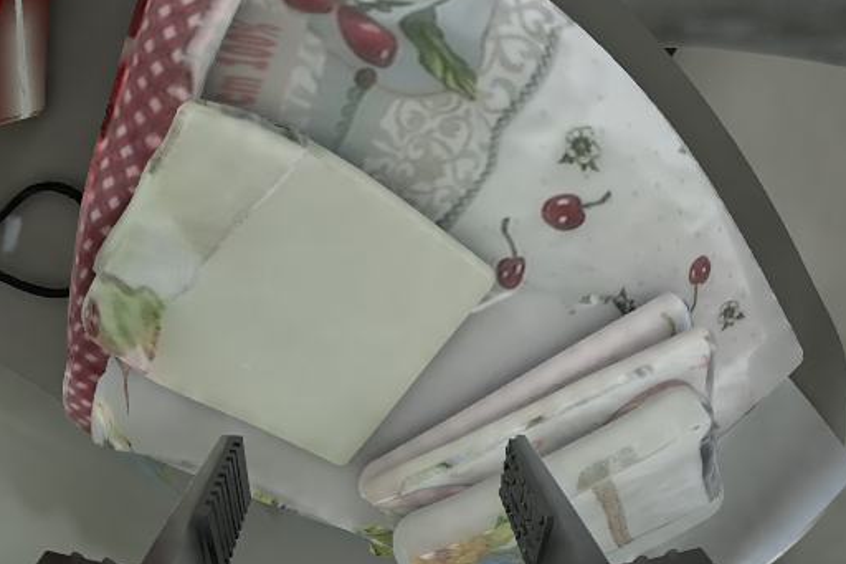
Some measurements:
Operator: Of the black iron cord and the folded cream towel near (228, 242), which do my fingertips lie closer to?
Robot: the folded cream towel
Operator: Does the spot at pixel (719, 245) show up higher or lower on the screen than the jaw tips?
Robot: higher
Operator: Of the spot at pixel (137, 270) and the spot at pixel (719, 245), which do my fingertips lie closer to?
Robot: the spot at pixel (137, 270)
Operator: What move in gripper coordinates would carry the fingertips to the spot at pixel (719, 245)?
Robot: 19.2 cm to the right, 6.4 cm up and 9.4 cm forward
